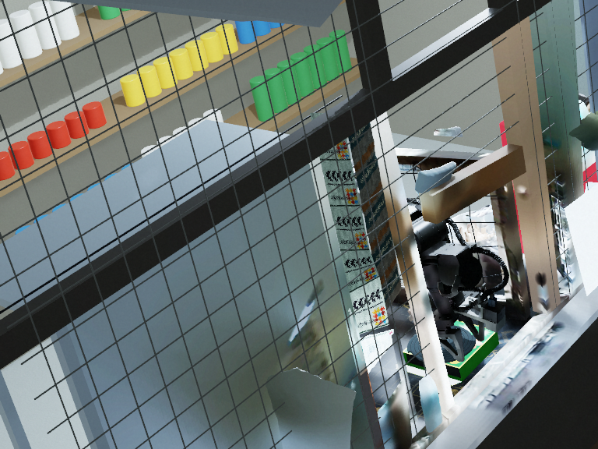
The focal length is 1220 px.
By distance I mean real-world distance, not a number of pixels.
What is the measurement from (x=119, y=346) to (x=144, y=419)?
0.127 m

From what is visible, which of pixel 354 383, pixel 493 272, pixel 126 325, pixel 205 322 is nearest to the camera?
pixel 126 325

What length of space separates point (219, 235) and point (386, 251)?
40.9 cm

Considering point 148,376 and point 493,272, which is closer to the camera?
point 148,376

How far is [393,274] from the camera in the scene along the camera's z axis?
2116mm

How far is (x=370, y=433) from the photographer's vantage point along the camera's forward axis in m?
2.137

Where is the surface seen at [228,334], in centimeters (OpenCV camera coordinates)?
(-10.5, 16.3, 183.0)

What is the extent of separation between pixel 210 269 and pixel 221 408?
0.225 m

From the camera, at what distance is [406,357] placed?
2.410 meters

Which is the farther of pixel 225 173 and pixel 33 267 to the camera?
pixel 225 173

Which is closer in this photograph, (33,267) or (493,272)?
(33,267)

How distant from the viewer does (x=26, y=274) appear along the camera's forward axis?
1.690m

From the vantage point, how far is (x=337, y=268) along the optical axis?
1.981 metres

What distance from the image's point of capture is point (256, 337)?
1877 millimetres

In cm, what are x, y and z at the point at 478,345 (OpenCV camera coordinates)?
(34.6, 23.4, 236.2)

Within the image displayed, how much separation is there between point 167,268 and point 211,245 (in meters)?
0.086

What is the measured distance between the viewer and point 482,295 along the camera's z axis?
7.293ft

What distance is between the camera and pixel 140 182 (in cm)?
188.2

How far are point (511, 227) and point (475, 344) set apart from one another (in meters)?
0.237

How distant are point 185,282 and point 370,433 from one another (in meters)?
0.560

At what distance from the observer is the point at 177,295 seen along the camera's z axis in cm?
173.9

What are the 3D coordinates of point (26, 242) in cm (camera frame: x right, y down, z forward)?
(-39.6, 2.5, 178.0)

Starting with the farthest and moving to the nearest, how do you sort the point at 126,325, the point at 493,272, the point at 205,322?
the point at 493,272 → the point at 205,322 → the point at 126,325
